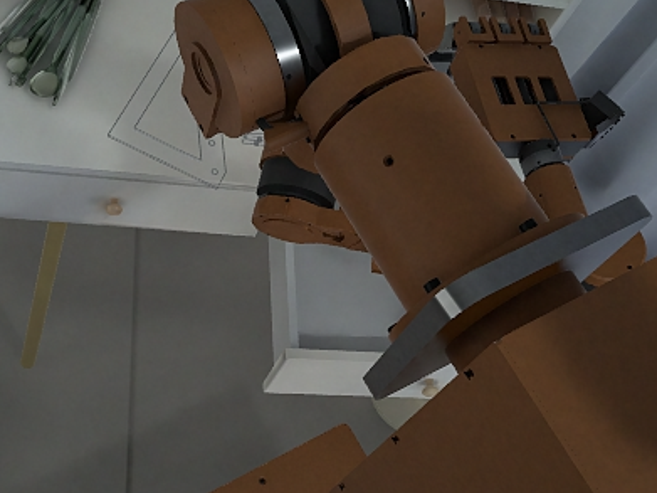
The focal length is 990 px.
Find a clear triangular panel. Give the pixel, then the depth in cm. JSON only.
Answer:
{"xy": [205, 169], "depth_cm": 118.7}

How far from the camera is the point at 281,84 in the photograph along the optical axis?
2.022ft

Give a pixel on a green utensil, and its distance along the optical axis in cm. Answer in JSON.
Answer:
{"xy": [47, 81], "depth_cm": 115.5}

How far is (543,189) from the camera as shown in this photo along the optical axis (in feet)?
3.249

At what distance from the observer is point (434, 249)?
569 mm

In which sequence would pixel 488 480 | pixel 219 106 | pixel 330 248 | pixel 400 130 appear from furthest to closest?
1. pixel 330 248
2. pixel 219 106
3. pixel 400 130
4. pixel 488 480

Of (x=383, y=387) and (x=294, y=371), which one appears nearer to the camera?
(x=383, y=387)

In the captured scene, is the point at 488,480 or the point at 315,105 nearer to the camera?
the point at 488,480

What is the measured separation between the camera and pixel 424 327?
0.536 meters

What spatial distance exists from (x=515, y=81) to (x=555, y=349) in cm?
61.1

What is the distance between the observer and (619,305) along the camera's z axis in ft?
1.665

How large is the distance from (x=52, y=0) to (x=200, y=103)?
0.648 metres

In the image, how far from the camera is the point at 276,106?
24.68 inches

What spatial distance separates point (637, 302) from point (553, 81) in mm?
596

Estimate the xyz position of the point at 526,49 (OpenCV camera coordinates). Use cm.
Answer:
(21.3, -21.2, 107.7)

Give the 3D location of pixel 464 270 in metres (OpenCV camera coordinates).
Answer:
(0.074, 0.013, 0.542)

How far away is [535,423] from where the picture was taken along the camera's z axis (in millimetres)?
473

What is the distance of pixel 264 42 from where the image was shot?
0.603 m

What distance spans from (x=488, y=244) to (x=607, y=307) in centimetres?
8.2
